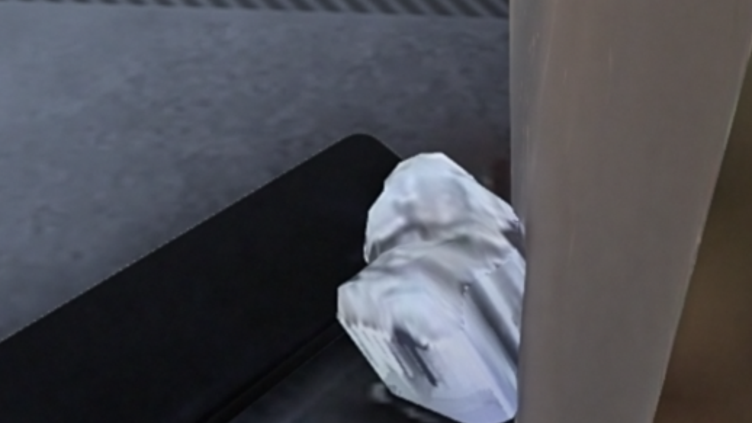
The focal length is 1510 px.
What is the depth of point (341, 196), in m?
0.356
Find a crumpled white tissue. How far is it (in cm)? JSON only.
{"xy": [460, 308], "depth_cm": 31.5}
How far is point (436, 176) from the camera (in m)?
0.331
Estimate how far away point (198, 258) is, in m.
0.340
